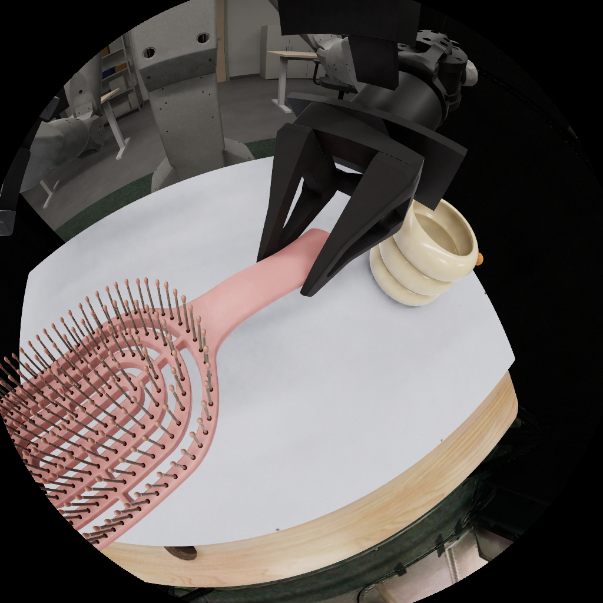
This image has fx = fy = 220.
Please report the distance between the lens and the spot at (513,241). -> 66.9 cm
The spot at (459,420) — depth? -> 19.3 cm
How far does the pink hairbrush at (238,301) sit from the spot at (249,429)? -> 15.6 cm
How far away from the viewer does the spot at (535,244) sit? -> 55.9 cm
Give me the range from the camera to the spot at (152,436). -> 16.1 cm
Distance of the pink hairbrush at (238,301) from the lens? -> 8.3 cm
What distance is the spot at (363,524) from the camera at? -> 15.6 cm
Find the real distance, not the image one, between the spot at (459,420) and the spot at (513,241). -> 102.1 cm
